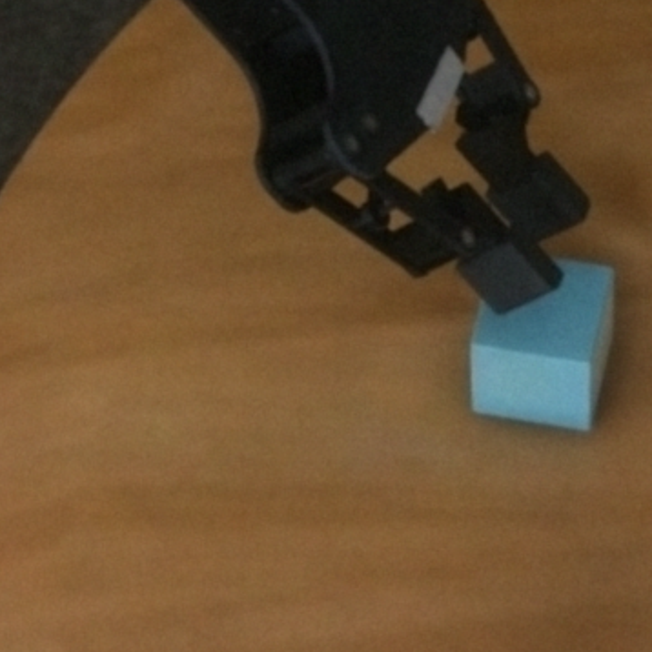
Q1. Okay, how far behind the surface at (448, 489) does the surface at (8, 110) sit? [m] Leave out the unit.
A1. 1.052

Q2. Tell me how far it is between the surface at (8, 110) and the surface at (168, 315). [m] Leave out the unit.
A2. 1.031

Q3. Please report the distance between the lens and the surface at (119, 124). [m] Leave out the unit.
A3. 1.054

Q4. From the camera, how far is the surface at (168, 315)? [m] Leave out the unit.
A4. 1.018

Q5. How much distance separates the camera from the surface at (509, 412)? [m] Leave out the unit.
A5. 0.992

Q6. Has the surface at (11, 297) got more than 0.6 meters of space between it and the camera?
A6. yep

